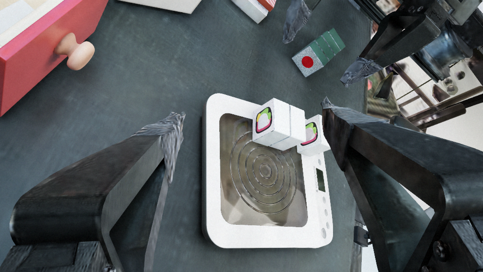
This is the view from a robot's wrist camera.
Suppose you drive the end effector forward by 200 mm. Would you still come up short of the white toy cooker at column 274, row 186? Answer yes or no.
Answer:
no
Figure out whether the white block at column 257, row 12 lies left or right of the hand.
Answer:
Should be right.
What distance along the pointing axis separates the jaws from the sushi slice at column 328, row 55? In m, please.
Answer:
0.328 m.
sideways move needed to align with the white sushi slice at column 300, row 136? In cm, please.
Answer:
For the white sushi slice at column 300, row 136: 6.1 cm right.
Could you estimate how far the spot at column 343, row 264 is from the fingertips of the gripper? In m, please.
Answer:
The fingertips are 0.343 m from the spot at column 343, row 264.
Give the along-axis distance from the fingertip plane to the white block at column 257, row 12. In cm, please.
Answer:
33.8 cm forward.
